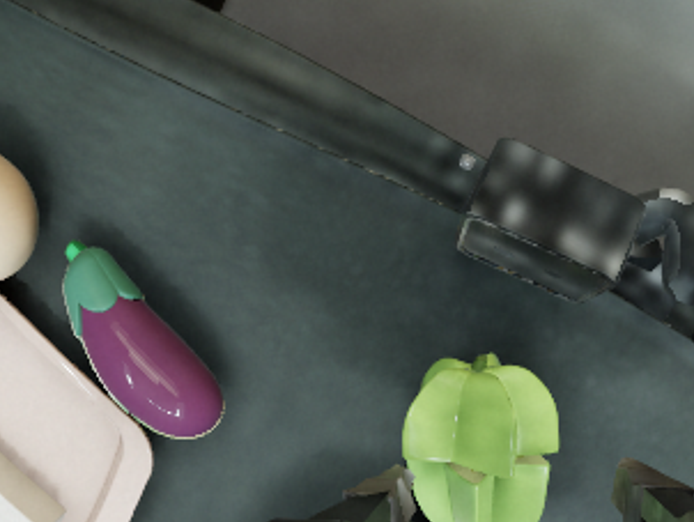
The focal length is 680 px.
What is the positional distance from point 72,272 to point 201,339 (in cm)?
5.5

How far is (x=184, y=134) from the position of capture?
0.248 metres

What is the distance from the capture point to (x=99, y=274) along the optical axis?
0.776 feet

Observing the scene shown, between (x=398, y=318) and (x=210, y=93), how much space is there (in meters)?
0.108

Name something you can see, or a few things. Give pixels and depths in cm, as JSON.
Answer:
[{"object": "light green vegetable", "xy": [502, 424], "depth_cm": 19.4}, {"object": "purple eggplant", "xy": [127, 369], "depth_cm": 22.8}]

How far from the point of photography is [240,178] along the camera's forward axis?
24.6 cm

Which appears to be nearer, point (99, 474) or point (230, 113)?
point (230, 113)

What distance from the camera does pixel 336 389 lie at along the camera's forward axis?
9.87 inches

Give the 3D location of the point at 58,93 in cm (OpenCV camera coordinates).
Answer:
(-11.7, -6.7, 25.4)

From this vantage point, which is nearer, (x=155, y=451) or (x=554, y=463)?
(x=554, y=463)

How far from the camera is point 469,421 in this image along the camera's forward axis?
0.663 ft

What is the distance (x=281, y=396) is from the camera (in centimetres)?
25.5

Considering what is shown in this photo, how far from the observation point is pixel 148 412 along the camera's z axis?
229mm

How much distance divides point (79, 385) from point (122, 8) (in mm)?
145

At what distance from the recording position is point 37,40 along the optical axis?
253mm

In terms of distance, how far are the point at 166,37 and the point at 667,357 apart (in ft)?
0.729

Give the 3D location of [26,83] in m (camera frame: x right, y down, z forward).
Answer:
(-0.134, -0.072, 0.257)
